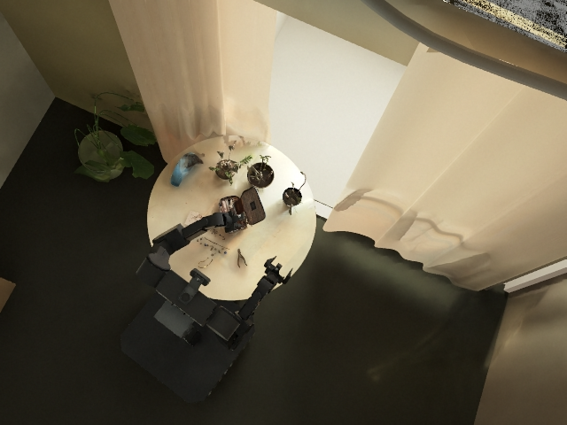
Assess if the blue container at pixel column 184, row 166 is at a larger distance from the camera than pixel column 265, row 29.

yes

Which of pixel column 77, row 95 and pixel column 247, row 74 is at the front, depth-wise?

pixel column 247, row 74

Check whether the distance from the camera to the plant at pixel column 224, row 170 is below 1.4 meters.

no

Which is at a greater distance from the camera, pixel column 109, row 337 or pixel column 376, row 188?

pixel column 109, row 337

